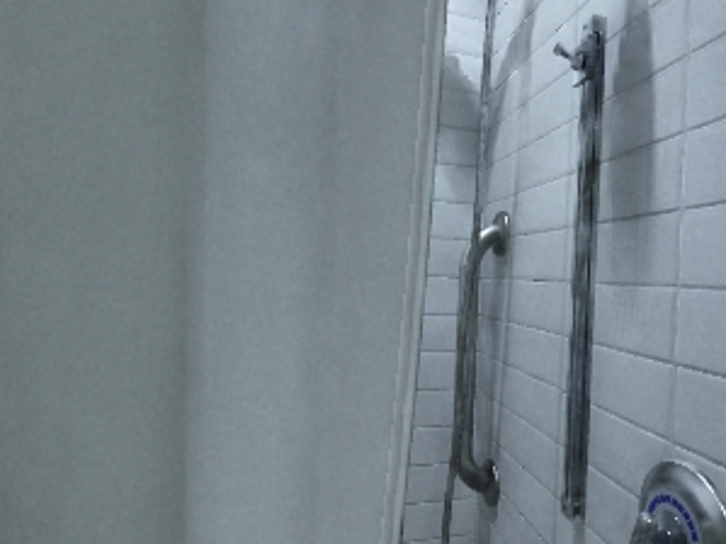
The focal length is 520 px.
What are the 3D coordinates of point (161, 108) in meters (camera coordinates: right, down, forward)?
(-0.050, -0.044, 0.159)

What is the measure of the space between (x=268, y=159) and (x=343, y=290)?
56 mm

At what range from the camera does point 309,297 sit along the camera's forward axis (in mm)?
169

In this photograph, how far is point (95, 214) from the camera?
0.461ft

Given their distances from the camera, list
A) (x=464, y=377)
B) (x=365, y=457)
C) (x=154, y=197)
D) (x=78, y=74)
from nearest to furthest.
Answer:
1. (x=365, y=457)
2. (x=78, y=74)
3. (x=154, y=197)
4. (x=464, y=377)

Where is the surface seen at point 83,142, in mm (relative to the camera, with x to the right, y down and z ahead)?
(-59, -29, 136)

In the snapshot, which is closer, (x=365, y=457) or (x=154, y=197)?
(x=365, y=457)

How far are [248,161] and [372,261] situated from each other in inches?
2.96

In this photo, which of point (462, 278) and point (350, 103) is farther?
point (462, 278)

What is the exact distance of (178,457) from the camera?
16.8 cm

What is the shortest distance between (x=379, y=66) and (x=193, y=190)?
0.07 m

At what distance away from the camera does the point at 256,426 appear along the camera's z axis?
0.18 m

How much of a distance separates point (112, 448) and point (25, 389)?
0.03 m

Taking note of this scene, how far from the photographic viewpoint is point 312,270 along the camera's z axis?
0.554 ft

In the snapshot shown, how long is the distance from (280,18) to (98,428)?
127mm

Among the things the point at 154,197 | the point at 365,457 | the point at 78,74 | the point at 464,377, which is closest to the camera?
the point at 365,457

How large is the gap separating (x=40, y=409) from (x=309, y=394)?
0.06 m

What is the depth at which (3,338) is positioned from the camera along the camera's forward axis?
0.396 feet

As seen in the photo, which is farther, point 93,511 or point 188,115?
point 188,115

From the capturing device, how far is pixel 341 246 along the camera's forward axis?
0.491 feet

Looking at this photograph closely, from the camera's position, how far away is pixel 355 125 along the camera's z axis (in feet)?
0.46

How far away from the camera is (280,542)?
0.566ft

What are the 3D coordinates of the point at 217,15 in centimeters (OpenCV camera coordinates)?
(-3.9, -7.6, 17.2)
